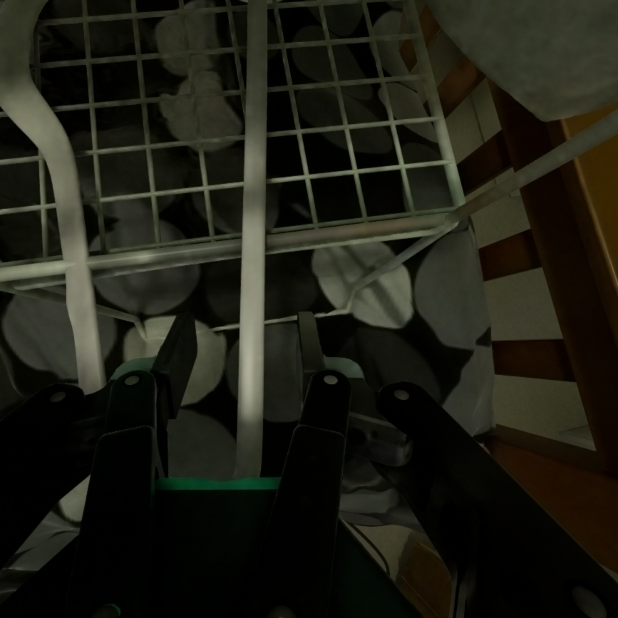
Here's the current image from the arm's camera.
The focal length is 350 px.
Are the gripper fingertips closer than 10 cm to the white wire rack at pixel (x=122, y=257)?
Yes.
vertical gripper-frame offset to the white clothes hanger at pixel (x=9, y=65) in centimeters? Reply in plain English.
In gripper coordinates, the vertical delta from the gripper's pointing axis to the white clothes hanger at pixel (x=9, y=65) is 10.5 cm up.
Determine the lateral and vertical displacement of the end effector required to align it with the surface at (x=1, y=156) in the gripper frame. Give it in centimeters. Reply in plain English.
Lining up the fingers on the surface at (x=1, y=156) means moving them 23.6 cm left and 4.8 cm up.
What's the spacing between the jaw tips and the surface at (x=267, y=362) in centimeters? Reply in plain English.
The surface at (x=267, y=362) lies roughly 19.4 cm from the fingertips.
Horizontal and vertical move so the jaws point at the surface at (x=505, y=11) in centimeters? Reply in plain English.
You point straight at the surface at (x=505, y=11) after moving 12.7 cm right and 13.0 cm up.
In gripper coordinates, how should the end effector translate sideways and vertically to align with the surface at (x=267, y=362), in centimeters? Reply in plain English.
The sideways and vertical offset from the gripper's axis to the surface at (x=267, y=362) is 0.5 cm right and 13.1 cm down.
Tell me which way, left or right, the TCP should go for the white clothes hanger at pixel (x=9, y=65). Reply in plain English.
With the gripper as reference, the white clothes hanger at pixel (x=9, y=65) sits to the left.
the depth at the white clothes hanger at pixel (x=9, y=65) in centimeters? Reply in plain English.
Measured from the camera, the white clothes hanger at pixel (x=9, y=65) is 17.4 cm away.
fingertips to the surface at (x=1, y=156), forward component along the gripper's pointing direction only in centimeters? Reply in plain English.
The remaining forward travel before the fingers are even with the surface at (x=1, y=156) is 20.8 cm.
